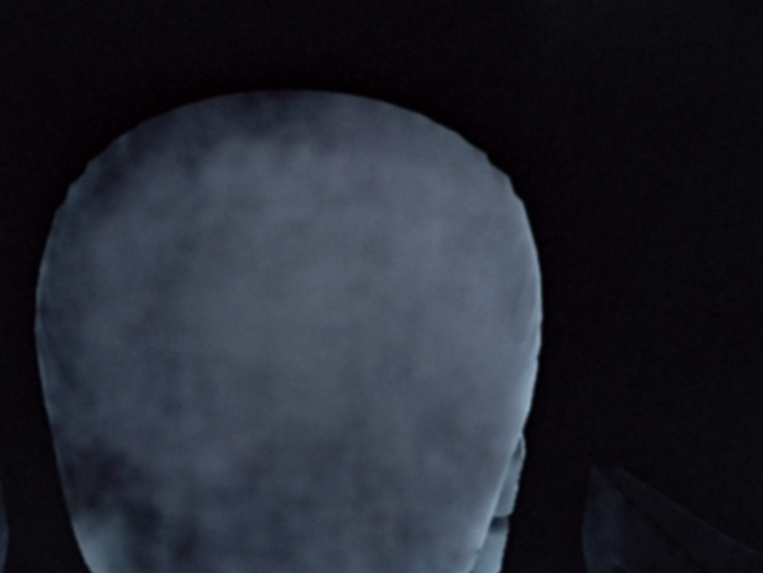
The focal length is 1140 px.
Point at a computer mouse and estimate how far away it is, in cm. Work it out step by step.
Pixel: (302, 402)
Edge pixels: (40, 377), (535, 377)
Size in the image = 535 - 40 = 495 px
True size: about 5.7 cm
Distance from the camera = focal length * true size / size in the image = 1140 * 5.7 / 495 = 13.1 cm
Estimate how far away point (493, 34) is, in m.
0.123
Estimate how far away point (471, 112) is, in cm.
13.1
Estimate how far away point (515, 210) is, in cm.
12.9
